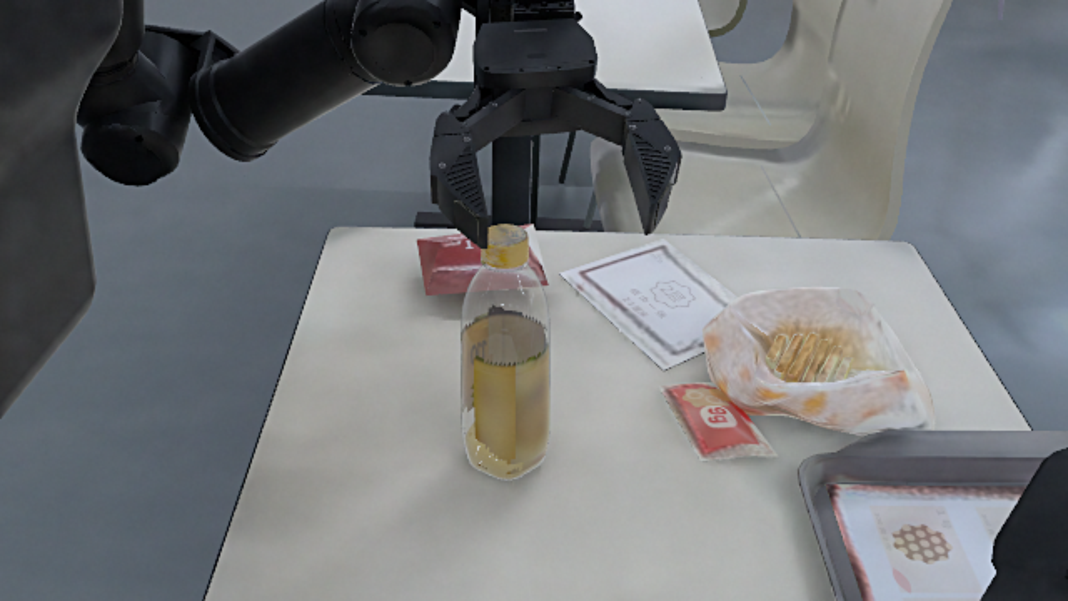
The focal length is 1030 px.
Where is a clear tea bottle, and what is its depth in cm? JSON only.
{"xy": [509, 358], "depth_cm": 67.4}
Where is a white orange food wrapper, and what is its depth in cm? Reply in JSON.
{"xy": [853, 403], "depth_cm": 74.2}
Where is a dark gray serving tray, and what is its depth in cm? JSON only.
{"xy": [905, 458], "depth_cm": 73.4}
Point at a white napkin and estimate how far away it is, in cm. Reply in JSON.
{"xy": [683, 301], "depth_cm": 93.8}
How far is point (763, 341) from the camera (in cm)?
82.5
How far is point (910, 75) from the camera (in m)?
1.534
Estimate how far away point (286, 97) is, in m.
0.800
